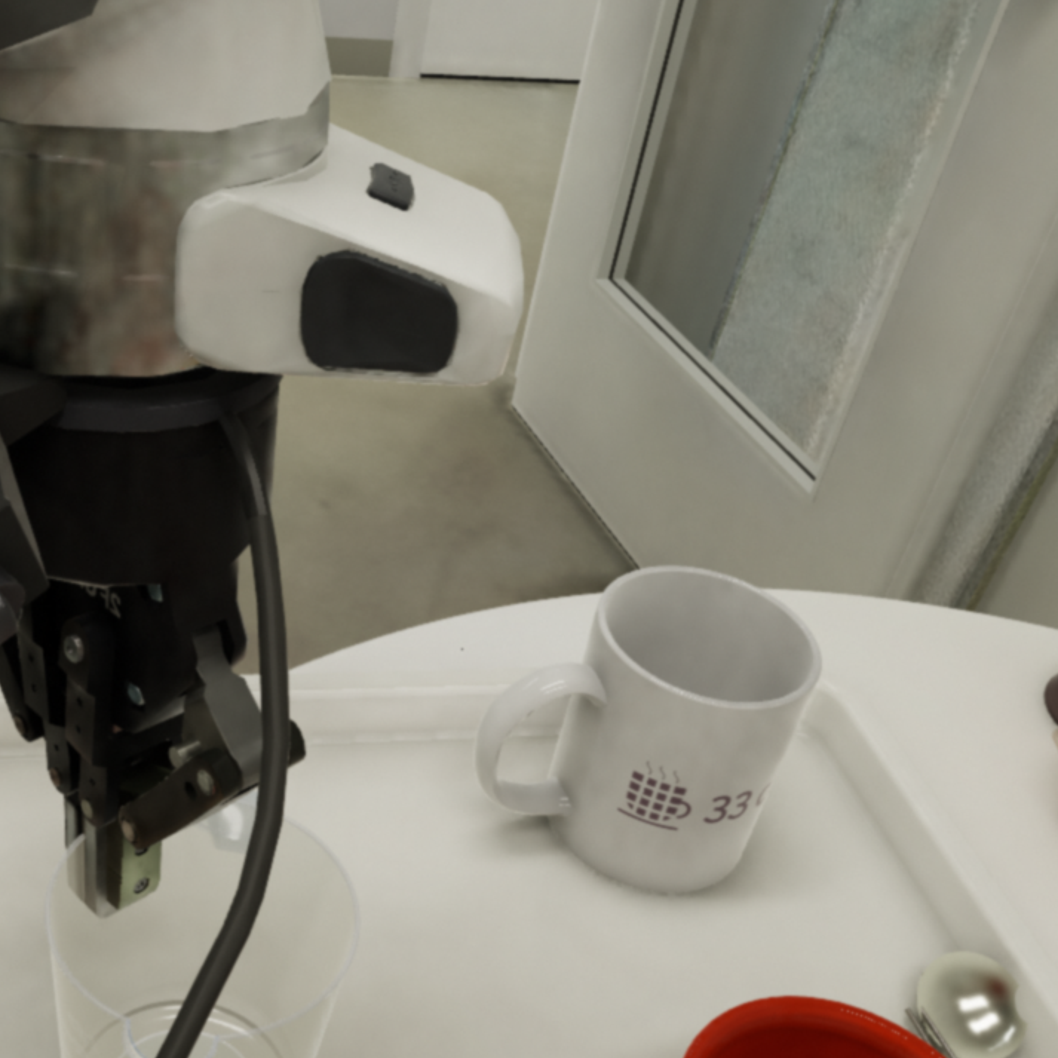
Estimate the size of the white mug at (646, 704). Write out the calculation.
Physical size ≈ 12.0 cm
Opposite edges: (579, 859), (706, 570)
Size in the image = √((706 - 579)² + (859 - 570)²) = 316 px
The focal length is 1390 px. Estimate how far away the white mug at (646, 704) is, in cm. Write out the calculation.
Distance = focal length · physical size / size in the image = 1390 · 12.0 / 316 = 52.8 cm
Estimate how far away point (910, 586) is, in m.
1.528
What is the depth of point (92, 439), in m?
0.281
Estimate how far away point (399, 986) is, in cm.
47.5
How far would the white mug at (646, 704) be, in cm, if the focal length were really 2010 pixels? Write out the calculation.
Distance = focal length · physical size / size in the image = 2010 · 12.0 / 316 = 76.3 cm
